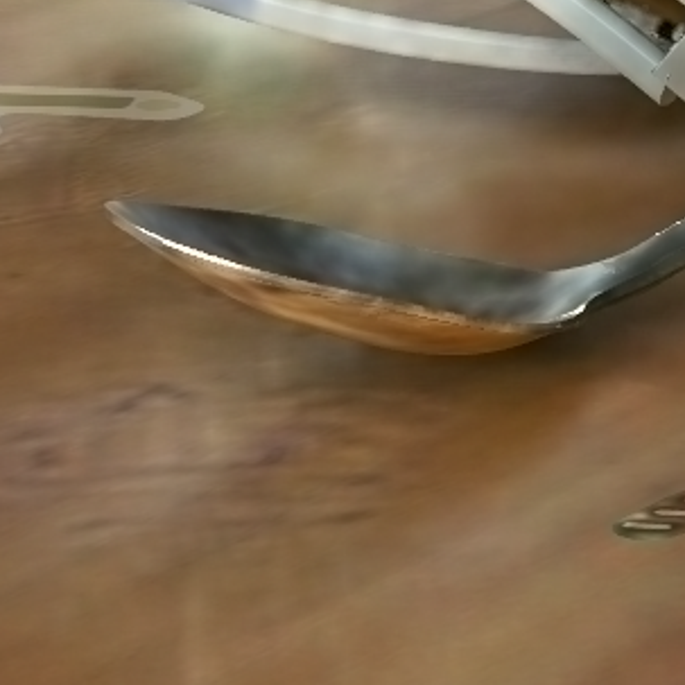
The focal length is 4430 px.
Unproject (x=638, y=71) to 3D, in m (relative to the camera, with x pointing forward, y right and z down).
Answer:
(0.512, 0.034, -0.031)

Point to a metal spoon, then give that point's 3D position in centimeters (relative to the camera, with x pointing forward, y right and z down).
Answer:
[421,295], at (46.7, 0.8, -0.5)

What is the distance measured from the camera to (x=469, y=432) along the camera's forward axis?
43.7 cm

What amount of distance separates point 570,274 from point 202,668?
9.3 cm

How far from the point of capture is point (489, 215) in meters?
0.499

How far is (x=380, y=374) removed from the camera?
45.4 cm

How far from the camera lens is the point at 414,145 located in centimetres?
52.5

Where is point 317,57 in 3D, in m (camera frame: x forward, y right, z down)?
(0.561, -0.003, -0.036)

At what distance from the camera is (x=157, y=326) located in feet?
1.543

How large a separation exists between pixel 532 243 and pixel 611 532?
8.3 cm

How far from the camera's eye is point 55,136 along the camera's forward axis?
53.5 cm

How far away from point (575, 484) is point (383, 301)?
0.094 feet

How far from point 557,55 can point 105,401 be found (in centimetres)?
10.4

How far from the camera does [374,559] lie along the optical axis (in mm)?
408

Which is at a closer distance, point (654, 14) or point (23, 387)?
point (23, 387)

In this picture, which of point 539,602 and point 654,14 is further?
point 654,14

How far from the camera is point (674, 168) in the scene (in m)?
0.512
